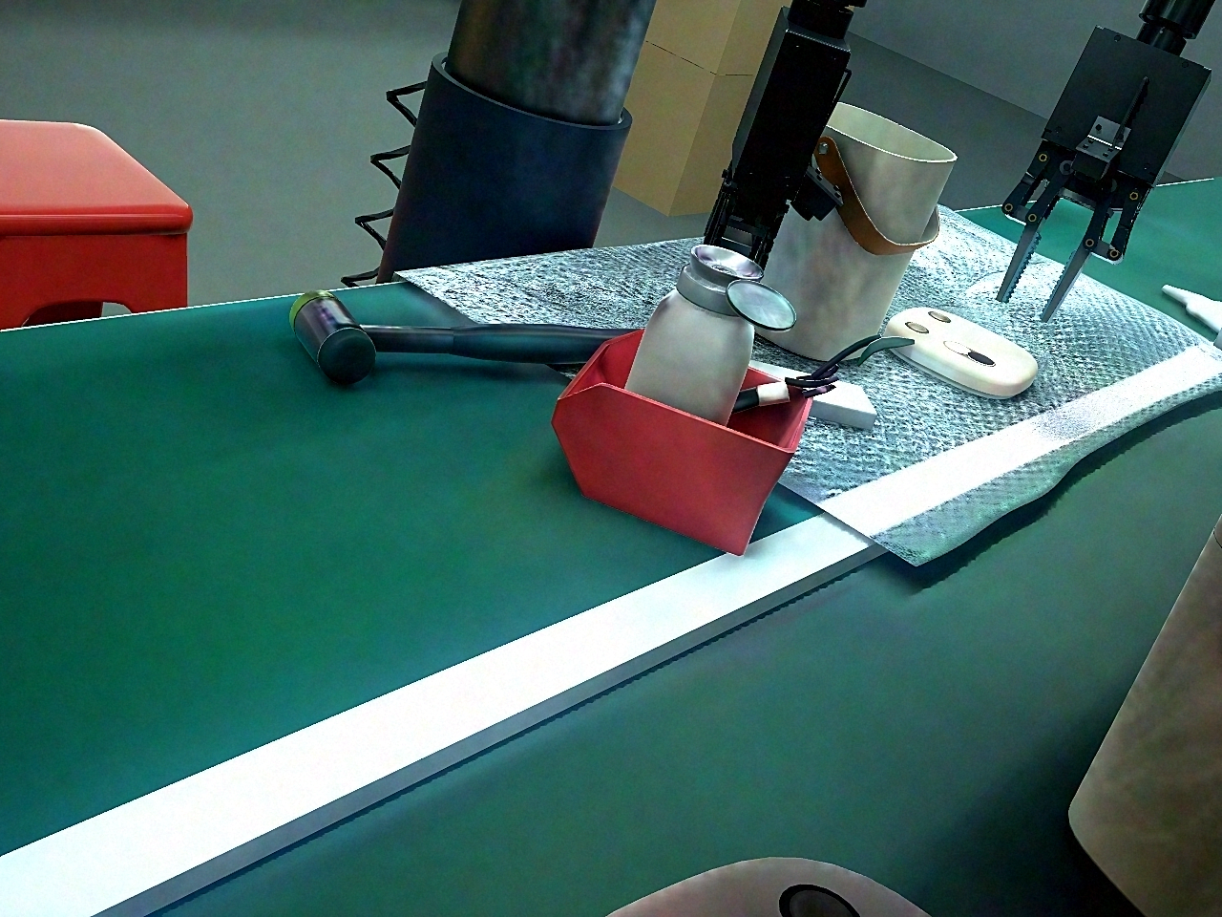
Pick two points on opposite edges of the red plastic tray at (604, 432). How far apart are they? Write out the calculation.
Actual size ≈ 12.6 cm
Edges: (563, 391), (780, 476)
Size in pixels = √((780 − 563)² + (476 − 391)²) = 233 px
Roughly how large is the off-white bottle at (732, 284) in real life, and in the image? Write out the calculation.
Actual size ≈ 6.1 cm
Edges: (682, 267), (792, 306)
Size in pixels = √((792 − 682)² + (306 − 267)²) = 117 px
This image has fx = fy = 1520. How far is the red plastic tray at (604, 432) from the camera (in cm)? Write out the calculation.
Distance = focal length × actual size ÷ size in pixels = 1520 × 12.6 ÷ 233 = 82.2 cm
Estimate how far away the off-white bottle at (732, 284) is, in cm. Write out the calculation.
Distance = focal length × actual size ÷ size in pixels = 1520 × 6.1 ÷ 117 = 79.2 cm
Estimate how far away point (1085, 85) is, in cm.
117.5
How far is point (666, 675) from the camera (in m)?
0.705
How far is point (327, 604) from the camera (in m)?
0.652
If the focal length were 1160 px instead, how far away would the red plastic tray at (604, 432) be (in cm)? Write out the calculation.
Distance = focal length × actual size ÷ size in pixels = 1160 × 12.6 ÷ 233 = 62.7 cm
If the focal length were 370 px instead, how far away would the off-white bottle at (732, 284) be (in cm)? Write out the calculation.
Distance = focal length × actual size ÷ size in pixels = 370 × 6.1 ÷ 117 = 19.3 cm
